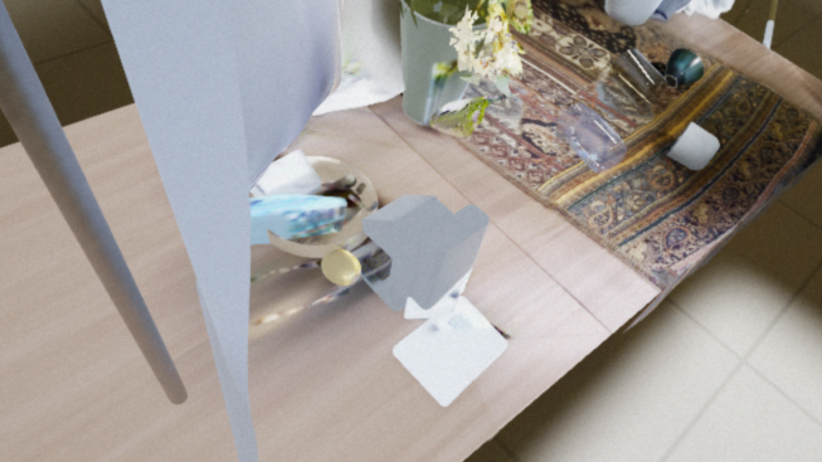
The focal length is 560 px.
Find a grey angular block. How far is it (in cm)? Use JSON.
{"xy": [450, 248], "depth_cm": 65.0}
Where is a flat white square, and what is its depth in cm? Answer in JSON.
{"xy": [460, 348], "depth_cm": 75.7}
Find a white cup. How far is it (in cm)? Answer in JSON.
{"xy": [689, 144], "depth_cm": 100.6}
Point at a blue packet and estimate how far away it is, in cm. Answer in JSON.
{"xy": [263, 210], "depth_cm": 76.6}
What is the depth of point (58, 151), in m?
0.31
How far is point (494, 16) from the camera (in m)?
0.80
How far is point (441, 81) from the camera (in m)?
0.92
